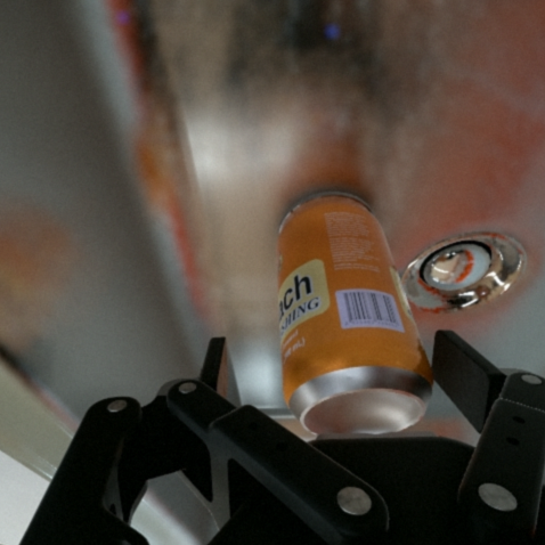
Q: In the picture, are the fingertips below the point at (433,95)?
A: yes
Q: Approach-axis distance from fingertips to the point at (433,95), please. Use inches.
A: 0.6 in
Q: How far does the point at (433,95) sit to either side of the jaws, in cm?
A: 4.3 cm right
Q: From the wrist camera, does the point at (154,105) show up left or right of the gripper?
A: left
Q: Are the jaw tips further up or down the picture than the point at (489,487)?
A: up
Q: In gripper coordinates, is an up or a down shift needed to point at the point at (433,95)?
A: up
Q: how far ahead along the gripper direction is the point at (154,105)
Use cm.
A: 1.7 cm
